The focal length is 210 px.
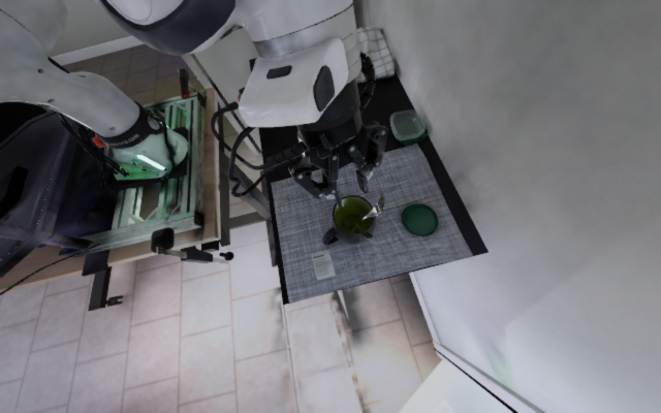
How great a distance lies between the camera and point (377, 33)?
2.418 ft

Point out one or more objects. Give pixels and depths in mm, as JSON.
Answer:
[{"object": "round green disc", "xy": [422, 219], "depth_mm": 527}, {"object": "small food container", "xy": [413, 126], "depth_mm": 627}]

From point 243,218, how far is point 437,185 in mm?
1099

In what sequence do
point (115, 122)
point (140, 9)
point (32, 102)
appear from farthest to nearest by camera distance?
point (115, 122) → point (32, 102) → point (140, 9)

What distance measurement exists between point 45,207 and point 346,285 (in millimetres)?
733

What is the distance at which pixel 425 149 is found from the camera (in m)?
0.603

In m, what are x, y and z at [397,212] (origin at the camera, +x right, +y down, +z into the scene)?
(0.174, 0.015, 0.543)

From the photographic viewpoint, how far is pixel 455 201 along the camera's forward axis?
1.769 ft

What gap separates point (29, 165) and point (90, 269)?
314 millimetres

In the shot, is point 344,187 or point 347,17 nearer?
point 347,17

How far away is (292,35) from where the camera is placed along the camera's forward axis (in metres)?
0.147

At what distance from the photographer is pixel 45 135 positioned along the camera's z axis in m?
0.587

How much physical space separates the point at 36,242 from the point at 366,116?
885 mm

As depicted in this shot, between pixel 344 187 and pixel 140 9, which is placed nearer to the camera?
pixel 140 9

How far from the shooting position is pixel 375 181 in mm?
580

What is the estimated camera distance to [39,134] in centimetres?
59.1

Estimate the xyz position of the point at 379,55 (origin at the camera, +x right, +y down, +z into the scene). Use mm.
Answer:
(173, -532, 731)

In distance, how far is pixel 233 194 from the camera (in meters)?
0.236
